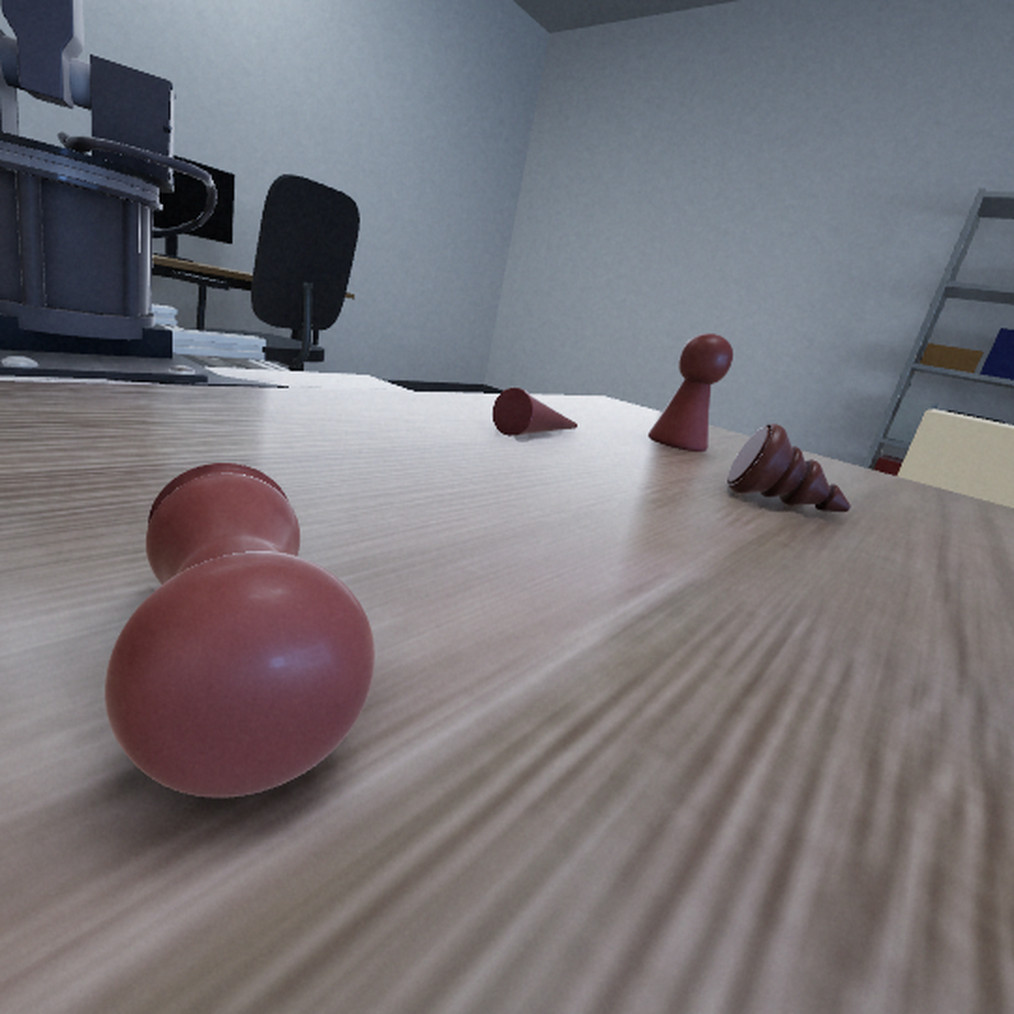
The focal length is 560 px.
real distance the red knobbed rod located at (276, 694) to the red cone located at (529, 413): 24 cm
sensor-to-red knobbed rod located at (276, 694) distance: 6 cm
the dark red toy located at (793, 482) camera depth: 25 cm
